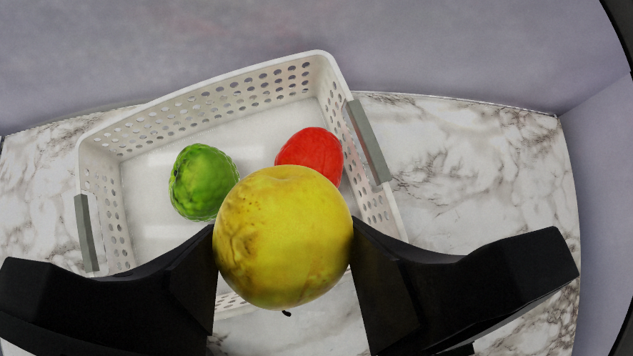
With the gripper as reference, the green round fake fruit @ column 202, row 169 sits to the left.
From the viewpoint of this photo, the white plastic basket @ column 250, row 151 is 304 millimetres away.
For the fingers to line up with the white plastic basket, the hand should shift 34 millimetres to the left.
